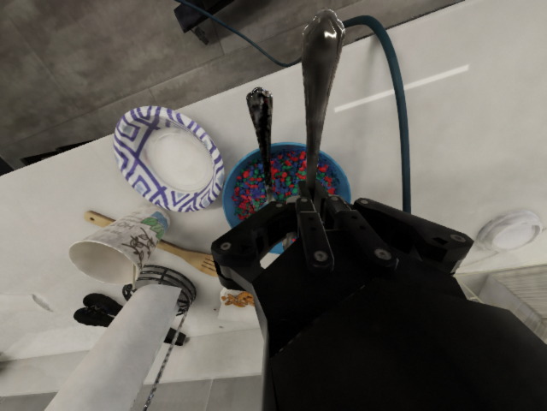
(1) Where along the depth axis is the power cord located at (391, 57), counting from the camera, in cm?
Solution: 18.8 centimeters
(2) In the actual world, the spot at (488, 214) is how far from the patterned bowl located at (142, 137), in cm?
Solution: 59.1 centimeters
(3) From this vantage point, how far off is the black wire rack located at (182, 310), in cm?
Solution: 44.2 centimeters
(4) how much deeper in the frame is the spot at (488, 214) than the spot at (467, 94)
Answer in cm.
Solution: 9.0 centimeters
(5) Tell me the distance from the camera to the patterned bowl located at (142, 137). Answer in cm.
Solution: 25.2 centimeters
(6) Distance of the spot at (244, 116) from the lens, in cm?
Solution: 24.9 centimeters
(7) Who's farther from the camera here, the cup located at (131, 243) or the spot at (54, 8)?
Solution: the spot at (54, 8)
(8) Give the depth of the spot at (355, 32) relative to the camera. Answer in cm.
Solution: 83.4 centimeters
